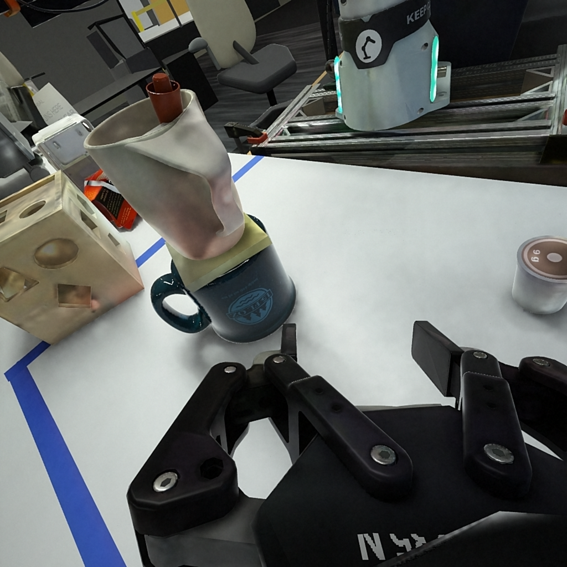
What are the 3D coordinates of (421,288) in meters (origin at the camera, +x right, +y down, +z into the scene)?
(0.133, 0.005, 0.289)

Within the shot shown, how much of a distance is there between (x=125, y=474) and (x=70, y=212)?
0.910 ft

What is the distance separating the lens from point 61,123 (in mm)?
651

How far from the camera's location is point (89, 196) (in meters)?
0.57

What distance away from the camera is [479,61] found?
531 mm

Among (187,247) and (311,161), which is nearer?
(187,247)

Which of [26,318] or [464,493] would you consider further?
[26,318]

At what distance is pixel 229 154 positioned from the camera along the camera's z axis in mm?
629

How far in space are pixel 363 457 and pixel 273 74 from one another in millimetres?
1953

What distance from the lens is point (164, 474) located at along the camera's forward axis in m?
0.07

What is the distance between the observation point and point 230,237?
23.6cm

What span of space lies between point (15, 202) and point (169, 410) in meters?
0.35

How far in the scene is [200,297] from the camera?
25.8cm

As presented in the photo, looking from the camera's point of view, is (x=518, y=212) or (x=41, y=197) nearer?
(x=518, y=212)

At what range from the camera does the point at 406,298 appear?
0.29 metres

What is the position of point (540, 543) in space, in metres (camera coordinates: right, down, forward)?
(0.028, 0.028, 0.033)

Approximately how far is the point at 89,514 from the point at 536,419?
0.32 metres

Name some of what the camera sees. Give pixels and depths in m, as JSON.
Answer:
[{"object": "wooden shape sorter box", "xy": [61, 255], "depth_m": 0.466}, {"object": "beige pitcher", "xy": [178, 207], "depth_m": 0.204}, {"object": "dark teal mug", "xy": [253, 290], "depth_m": 0.263}, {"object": "chair", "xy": [262, 80], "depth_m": 1.615}]
